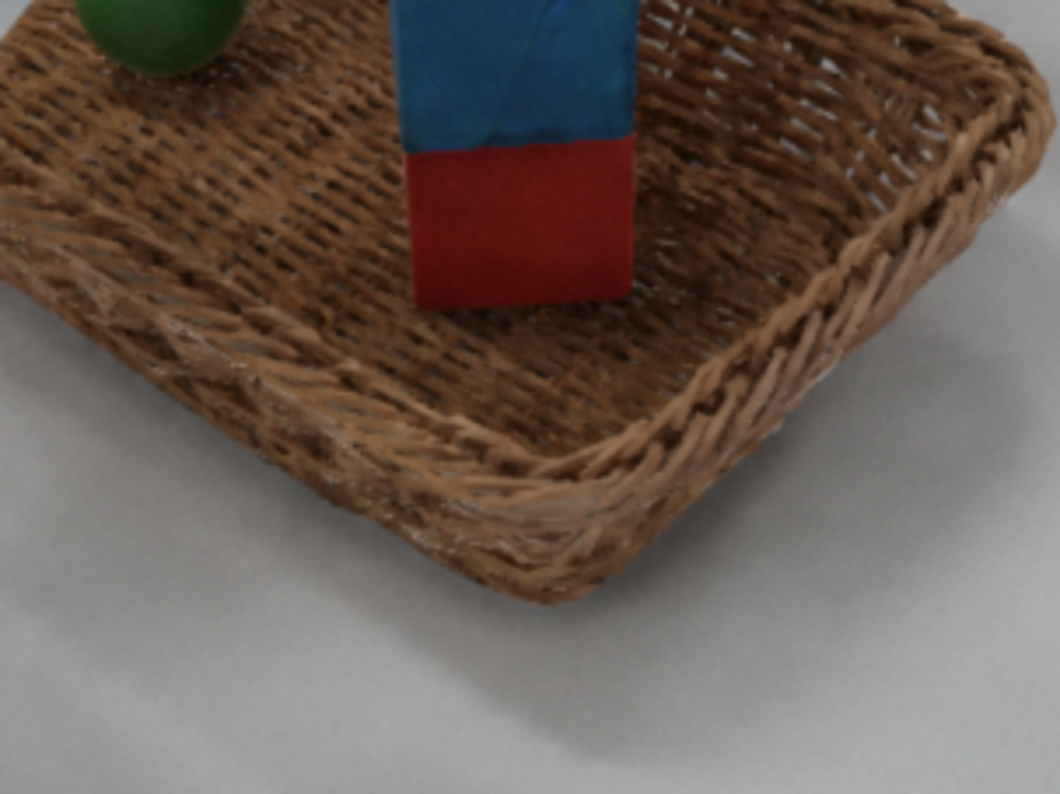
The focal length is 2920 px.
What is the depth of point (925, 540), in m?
0.639
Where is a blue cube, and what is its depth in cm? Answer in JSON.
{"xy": [474, 19], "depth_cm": 60.2}
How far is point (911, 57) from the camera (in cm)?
66.4
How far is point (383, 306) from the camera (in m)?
0.672
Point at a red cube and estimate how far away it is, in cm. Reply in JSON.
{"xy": [554, 232], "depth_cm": 64.7}
